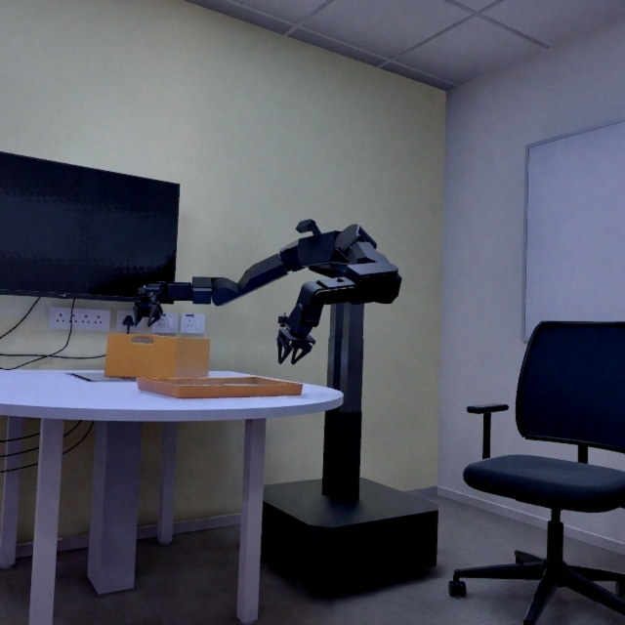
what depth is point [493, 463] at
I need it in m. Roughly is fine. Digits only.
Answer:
2.1
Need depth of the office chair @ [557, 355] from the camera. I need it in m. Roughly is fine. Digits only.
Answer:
2.3
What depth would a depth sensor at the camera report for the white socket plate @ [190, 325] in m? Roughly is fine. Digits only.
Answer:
2.8
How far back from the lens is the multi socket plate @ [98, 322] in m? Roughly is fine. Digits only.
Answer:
2.5
